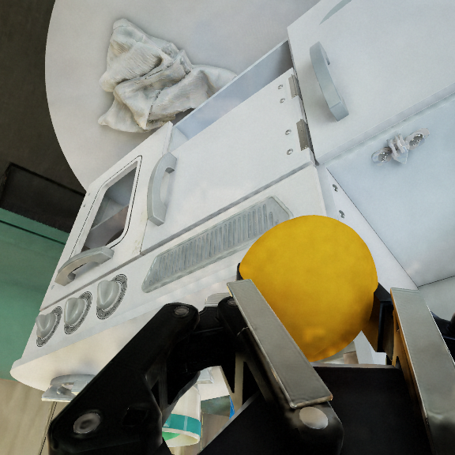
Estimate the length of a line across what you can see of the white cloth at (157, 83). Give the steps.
Actual span ≈ 17.6 cm
Opposite edges: (134, 131), (176, 47)
Apparent span = sqrt((176 - 134)^2 + (131 - 47)^2) = 94 px
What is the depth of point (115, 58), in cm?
56.7
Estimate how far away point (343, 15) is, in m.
0.406
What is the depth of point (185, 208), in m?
0.409
